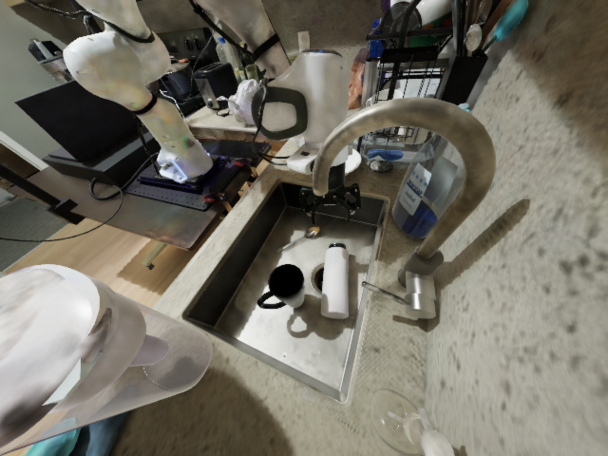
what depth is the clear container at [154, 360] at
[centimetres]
23.7 cm.
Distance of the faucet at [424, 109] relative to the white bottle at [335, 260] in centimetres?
44.7 cm.
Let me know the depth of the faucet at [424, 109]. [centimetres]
17.6 cm.
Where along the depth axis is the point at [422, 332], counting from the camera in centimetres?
36.5 cm.
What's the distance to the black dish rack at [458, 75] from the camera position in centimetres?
39.8 cm.
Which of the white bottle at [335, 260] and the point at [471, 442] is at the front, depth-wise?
The point at [471, 442].
